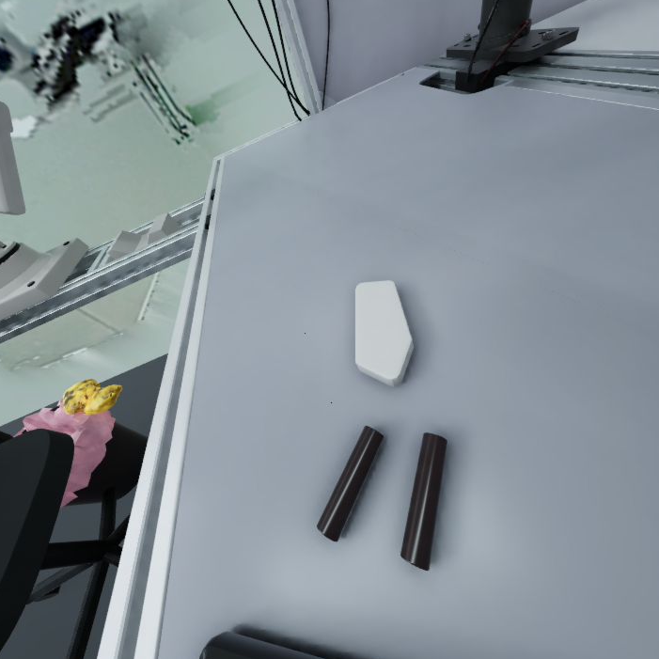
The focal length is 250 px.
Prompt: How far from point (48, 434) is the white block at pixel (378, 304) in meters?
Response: 0.933 meters

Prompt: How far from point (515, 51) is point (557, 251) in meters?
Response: 0.365 meters

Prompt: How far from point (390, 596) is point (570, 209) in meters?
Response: 0.239 meters

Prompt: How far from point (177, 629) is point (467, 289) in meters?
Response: 0.213 meters

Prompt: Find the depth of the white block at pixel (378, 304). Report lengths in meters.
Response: 0.156 meters

